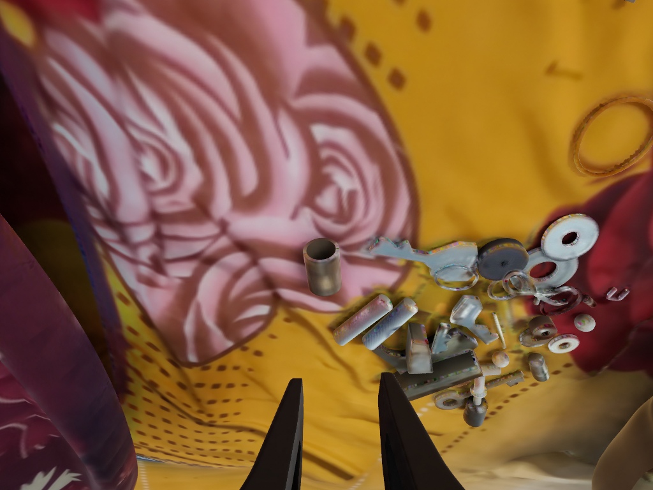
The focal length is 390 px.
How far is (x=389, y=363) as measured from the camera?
0.706ft

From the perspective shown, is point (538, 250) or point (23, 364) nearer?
point (23, 364)

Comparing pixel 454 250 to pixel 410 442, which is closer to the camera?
pixel 410 442

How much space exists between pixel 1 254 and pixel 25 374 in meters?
0.034

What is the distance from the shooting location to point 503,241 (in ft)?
0.524

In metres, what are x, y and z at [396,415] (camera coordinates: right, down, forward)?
(0.016, 0.040, 0.090)

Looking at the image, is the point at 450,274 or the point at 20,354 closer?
the point at 20,354

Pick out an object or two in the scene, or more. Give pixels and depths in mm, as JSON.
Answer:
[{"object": "dark grey cylinder", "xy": [476, 408], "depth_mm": 236}, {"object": "metal hook", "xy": [534, 291], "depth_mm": 174}]

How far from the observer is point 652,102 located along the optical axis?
122mm

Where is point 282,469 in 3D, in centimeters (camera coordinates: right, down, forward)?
(-0.9, 4.6, 7.8)

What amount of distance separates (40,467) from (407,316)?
0.562 feet

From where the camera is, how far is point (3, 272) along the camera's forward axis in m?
0.082

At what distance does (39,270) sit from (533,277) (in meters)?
0.182

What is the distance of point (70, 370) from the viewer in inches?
4.18

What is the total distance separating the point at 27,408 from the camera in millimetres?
132

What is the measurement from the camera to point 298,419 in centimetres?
9.4

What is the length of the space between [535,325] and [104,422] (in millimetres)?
190

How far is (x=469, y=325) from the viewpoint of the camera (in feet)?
0.627
